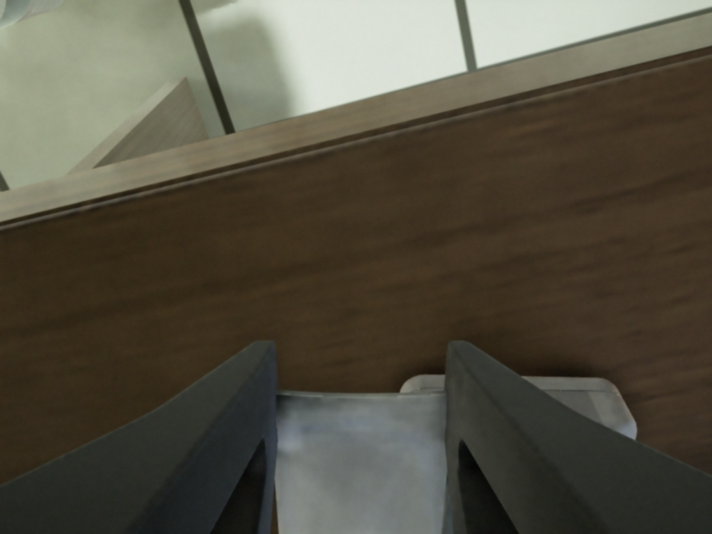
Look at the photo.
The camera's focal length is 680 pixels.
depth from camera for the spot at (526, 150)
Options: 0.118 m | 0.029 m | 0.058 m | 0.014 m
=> 0.118 m
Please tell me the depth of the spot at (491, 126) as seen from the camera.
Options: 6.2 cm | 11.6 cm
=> 11.6 cm
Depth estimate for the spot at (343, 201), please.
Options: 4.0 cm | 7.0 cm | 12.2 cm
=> 12.2 cm
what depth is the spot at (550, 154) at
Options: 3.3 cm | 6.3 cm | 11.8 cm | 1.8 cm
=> 11.8 cm
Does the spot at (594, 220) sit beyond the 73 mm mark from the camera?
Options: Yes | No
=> Yes
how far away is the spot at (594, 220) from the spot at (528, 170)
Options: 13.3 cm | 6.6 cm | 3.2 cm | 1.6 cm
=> 1.6 cm
